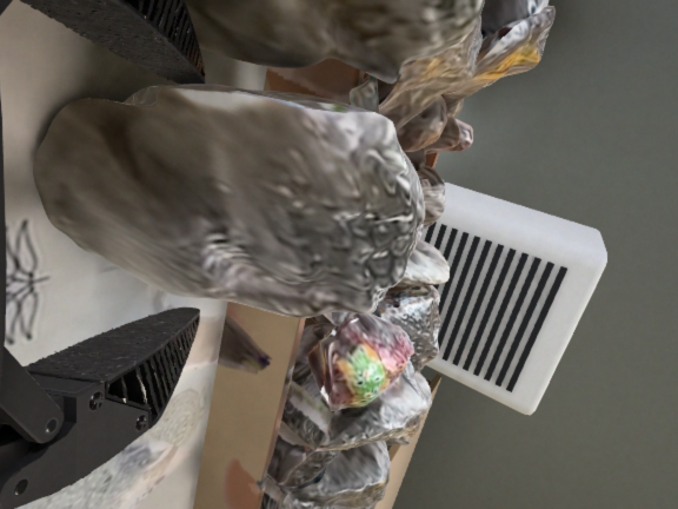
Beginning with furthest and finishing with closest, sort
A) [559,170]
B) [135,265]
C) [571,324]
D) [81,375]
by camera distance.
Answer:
1. [559,170]
2. [571,324]
3. [135,265]
4. [81,375]

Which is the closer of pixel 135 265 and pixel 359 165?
pixel 359 165

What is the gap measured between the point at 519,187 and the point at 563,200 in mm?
194

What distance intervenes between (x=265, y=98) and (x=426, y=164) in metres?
0.35

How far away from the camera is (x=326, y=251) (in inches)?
6.55

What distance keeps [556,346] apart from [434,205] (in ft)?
3.38

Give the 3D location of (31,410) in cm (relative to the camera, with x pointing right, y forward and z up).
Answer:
(-6.8, 9.5, -3.5)

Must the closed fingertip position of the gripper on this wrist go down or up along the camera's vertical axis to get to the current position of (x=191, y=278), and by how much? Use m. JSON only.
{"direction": "down", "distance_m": 0.035}

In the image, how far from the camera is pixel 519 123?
1.88 metres

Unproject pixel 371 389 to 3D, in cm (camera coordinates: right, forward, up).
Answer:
(2.4, 30.9, -10.0)

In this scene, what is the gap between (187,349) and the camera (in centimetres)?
16.6

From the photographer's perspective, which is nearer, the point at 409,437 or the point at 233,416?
the point at 233,416

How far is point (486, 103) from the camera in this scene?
1.92 m

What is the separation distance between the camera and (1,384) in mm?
87

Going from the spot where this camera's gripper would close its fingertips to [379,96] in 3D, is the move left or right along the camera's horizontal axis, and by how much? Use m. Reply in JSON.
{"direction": "right", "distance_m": 0.084}

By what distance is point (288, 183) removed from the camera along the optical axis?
15.5cm

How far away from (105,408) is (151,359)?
0.02 meters

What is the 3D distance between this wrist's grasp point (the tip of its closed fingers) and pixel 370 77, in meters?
0.12

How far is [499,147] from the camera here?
1.94m

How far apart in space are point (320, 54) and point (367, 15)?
22mm

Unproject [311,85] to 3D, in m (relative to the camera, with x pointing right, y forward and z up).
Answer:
(-0.017, 0.262, 0.106)

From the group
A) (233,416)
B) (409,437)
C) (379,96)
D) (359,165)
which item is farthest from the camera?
(409,437)

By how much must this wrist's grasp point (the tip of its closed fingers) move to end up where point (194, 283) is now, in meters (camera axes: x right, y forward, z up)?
(-0.003, -0.016, -0.038)

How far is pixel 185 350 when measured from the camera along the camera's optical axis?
164mm

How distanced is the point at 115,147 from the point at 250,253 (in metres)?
0.07

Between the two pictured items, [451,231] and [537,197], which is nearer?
[451,231]

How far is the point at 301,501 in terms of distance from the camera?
0.37m
